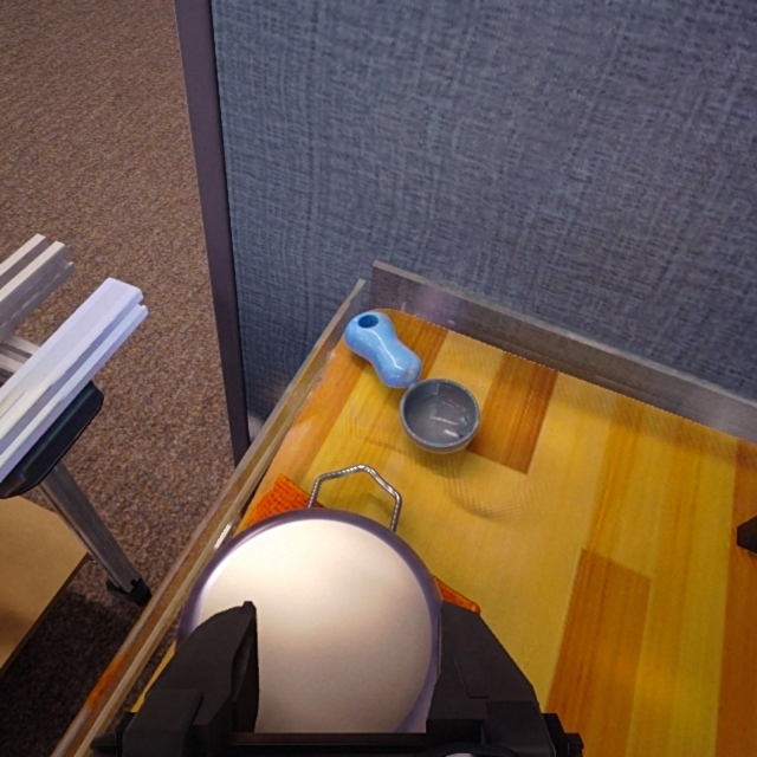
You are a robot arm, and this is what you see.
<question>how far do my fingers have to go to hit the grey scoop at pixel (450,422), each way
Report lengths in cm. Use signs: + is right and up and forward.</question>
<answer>[4.1, 3.1, 12.8]</answer>
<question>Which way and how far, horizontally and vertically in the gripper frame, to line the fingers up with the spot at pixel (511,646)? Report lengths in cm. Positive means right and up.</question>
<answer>[5.8, -4.0]</answer>
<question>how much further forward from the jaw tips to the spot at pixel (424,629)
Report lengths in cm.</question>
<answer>3.1</answer>
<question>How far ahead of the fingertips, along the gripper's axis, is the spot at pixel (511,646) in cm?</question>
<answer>6.4</answer>
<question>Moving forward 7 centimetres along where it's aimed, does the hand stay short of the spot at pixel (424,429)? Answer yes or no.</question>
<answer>yes</answer>
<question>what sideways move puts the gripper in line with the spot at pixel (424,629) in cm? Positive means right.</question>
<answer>2.2</answer>
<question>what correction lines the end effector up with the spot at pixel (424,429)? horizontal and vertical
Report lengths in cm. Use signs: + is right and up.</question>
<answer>[2.9, 2.9]</answer>
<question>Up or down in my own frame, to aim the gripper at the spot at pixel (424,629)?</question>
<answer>down</answer>
